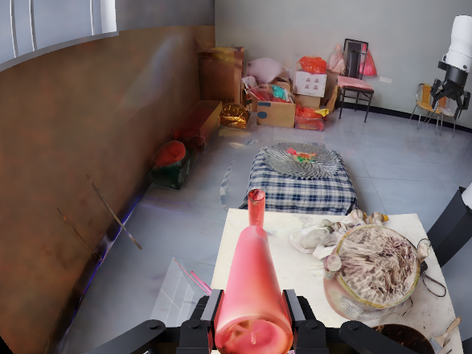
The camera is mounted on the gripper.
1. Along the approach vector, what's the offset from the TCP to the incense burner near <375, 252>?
19 centimeters.
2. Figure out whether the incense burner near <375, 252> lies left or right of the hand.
Right.
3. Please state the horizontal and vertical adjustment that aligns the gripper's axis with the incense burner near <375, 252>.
Right by 20 centimeters; down by 5 centimeters.
